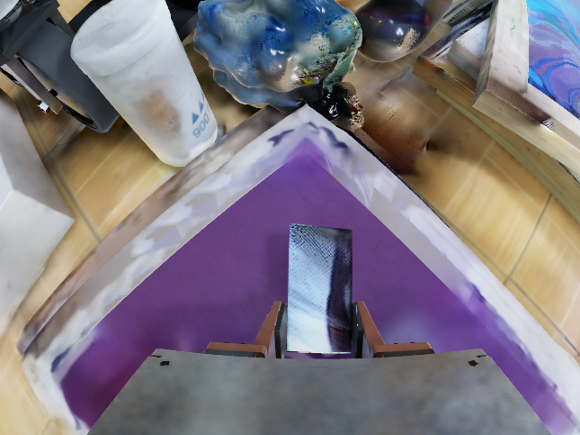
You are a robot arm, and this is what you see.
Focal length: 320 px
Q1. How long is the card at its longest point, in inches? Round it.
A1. The estimated length of the card is 3 inches.

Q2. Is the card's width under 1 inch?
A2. nope

